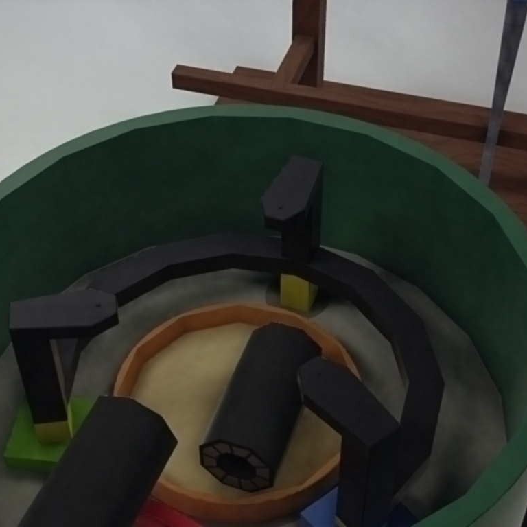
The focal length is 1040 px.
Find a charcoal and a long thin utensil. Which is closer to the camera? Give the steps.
Charcoal: pixel (140, 449), depth ≈ 23.9 cm
Long thin utensil: pixel (512, 18), depth ≈ 36.5 cm
Comparison: 23.9 < 36.5
Closer to the camera: charcoal
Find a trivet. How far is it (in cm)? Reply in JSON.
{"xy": [59, 327], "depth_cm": 27.4}
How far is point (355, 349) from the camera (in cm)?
33.8
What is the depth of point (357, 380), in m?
0.256
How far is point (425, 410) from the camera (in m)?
0.291
